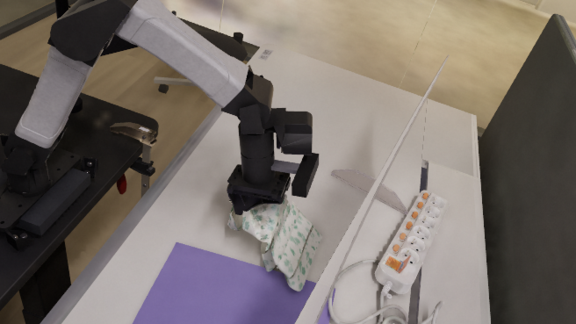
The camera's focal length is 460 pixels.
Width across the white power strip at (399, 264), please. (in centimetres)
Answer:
Something like 7.3 cm.
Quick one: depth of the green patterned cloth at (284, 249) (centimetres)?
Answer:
86.4 cm, roughly.
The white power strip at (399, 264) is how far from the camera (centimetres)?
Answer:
Somewhere near 91.7 cm.
